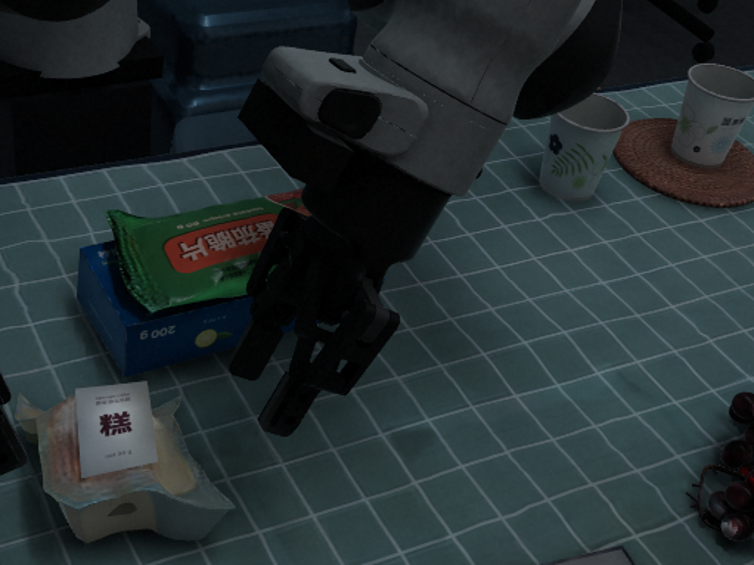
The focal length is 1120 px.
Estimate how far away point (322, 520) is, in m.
0.71
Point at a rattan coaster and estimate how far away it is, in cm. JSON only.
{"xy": [745, 173], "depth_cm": 110.1}
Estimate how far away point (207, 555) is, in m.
0.67
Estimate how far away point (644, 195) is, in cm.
105.6
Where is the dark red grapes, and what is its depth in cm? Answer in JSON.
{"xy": [739, 517], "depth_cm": 72.4}
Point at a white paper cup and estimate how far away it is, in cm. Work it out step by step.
Position in the image: (576, 171)
Opposite edges: (551, 194), (602, 95)
Span in pixels = sqrt((602 - 551)^2 + (194 - 95)^2) = 111 px
Physical span ≈ 10.1 cm
Depth = focal length * physical span / span in pixels = 1120 * 10.1 / 111 = 101.9 cm
